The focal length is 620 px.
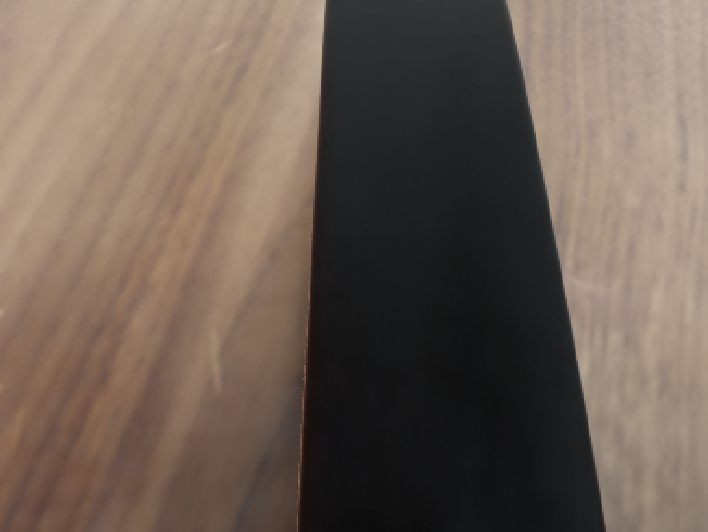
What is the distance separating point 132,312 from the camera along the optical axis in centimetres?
13.5

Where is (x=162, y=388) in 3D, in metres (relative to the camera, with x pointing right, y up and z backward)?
(-0.039, -0.025, -0.127)

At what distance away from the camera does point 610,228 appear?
14.5 cm

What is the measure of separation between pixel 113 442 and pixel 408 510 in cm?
8.3

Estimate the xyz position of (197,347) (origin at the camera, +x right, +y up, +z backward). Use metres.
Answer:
(-0.033, -0.017, -0.131)

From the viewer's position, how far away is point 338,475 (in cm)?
6.0

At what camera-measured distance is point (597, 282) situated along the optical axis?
13.7 centimetres

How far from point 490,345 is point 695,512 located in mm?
78

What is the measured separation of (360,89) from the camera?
0.091 m

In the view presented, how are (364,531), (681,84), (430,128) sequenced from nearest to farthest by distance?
1. (364,531)
2. (430,128)
3. (681,84)

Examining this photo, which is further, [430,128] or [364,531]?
[430,128]

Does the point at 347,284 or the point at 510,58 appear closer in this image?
the point at 347,284

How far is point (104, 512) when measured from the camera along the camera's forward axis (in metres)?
0.115

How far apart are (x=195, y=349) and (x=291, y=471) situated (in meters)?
0.033

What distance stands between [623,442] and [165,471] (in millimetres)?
89

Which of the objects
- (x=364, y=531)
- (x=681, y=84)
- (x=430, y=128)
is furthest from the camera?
(x=681, y=84)

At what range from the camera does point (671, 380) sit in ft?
0.412

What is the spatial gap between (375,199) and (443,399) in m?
0.028

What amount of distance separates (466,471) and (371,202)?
0.035 metres

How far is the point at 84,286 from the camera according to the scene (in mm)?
139

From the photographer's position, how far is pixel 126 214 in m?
0.148

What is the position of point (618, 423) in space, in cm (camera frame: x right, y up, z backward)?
(5.3, -3.2, -12.1)

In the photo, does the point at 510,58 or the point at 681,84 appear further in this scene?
the point at 681,84
